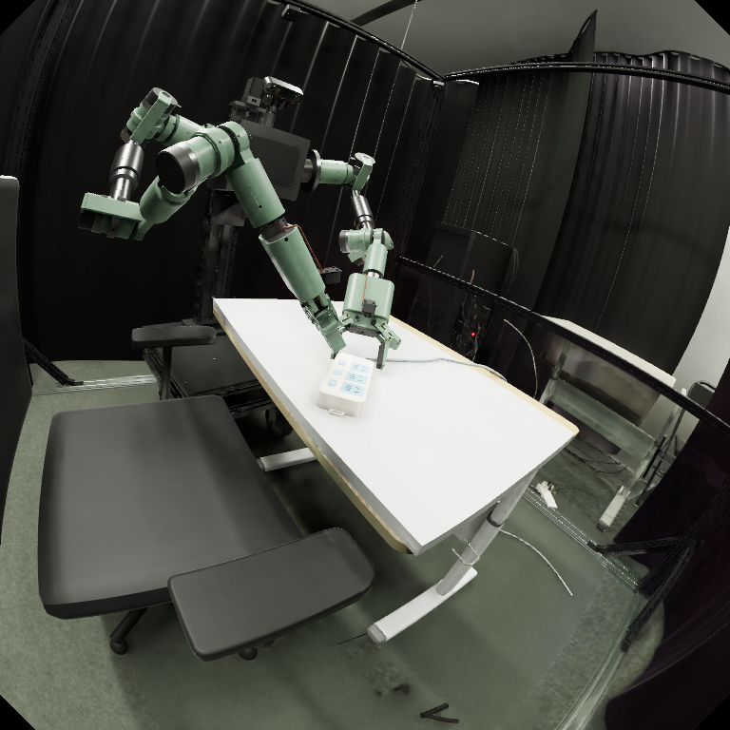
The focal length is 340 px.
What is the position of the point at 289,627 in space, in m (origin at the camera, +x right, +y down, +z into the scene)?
(-0.072, 0.252, 0.251)

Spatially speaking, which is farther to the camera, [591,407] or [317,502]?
[591,407]

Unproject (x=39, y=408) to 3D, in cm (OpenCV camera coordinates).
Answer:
(-145.4, 19.3, 100.7)

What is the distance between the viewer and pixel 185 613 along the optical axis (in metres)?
0.227

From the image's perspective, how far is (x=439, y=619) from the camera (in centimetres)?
76.8

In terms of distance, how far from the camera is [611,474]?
1.660 meters

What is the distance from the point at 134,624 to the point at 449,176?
100.33 inches

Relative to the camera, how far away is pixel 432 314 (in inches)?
85.25

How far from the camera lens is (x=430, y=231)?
2082mm

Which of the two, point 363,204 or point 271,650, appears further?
point 363,204

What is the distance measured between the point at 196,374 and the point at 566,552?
1.544 metres

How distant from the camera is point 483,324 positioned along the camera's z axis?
2.210 metres

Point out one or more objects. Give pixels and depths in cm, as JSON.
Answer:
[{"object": "white power strip", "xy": [349, 384], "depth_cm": 51.5}]

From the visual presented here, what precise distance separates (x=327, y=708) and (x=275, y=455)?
0.898 metres

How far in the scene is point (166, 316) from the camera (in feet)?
5.194

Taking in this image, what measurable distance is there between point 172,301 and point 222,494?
4.642 ft

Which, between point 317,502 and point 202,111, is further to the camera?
point 202,111

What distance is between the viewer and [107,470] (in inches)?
18.53
